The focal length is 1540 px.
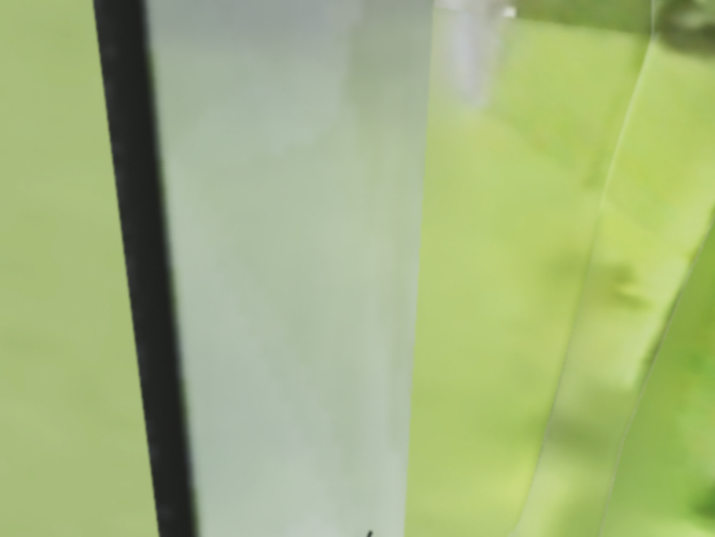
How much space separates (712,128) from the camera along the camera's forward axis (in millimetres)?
1023

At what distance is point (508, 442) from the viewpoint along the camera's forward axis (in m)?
1.299

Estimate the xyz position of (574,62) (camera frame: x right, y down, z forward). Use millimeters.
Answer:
(142, -134, 997)

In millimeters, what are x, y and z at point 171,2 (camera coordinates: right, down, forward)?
(-3, -4, 25)

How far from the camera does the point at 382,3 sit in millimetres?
101

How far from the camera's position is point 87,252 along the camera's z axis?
1.176 meters

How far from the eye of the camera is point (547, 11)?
38.63 inches

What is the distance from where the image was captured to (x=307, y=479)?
56 millimetres

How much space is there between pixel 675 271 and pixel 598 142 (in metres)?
0.143

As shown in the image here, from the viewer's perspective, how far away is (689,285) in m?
1.253

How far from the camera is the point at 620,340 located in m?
1.197

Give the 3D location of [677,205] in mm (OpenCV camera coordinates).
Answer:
(226, -44, 1081)

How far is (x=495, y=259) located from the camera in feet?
3.737
